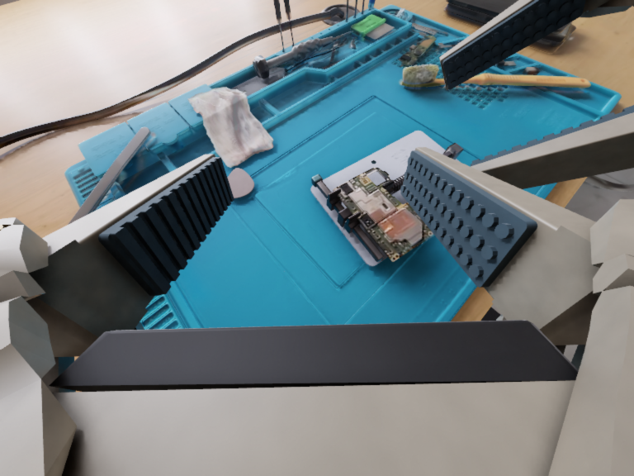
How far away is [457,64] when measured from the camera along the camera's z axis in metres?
0.11

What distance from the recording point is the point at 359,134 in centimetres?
18.6

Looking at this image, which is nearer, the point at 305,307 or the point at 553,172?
the point at 553,172

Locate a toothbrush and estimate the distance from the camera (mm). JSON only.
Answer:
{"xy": [510, 78], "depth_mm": 200}

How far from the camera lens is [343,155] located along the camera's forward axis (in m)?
0.17

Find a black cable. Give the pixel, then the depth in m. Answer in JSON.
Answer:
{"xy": [129, 101], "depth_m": 0.201}

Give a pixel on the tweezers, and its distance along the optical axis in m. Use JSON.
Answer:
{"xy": [121, 158], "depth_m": 0.155}

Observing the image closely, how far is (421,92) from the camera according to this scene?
0.21m

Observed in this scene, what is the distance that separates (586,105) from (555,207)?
0.29 metres

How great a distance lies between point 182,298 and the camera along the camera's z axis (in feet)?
0.41

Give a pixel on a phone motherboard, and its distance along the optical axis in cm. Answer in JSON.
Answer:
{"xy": [365, 197], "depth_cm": 13.2}

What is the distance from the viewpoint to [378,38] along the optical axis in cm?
24.7

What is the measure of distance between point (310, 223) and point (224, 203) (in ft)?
0.25

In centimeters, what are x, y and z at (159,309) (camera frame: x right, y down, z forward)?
(-10.1, 4.6, 12.4)

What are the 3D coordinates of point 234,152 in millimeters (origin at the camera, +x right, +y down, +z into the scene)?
(-74, -77, 172)

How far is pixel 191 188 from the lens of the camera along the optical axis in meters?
0.06

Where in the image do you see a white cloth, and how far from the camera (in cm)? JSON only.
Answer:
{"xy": [233, 140], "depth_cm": 17.4}

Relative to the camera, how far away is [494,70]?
0.712 ft

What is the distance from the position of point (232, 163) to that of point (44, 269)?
160mm

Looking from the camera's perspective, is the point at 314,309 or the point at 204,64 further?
the point at 204,64

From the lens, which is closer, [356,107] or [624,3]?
[624,3]

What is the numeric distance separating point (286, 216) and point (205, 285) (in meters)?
0.07
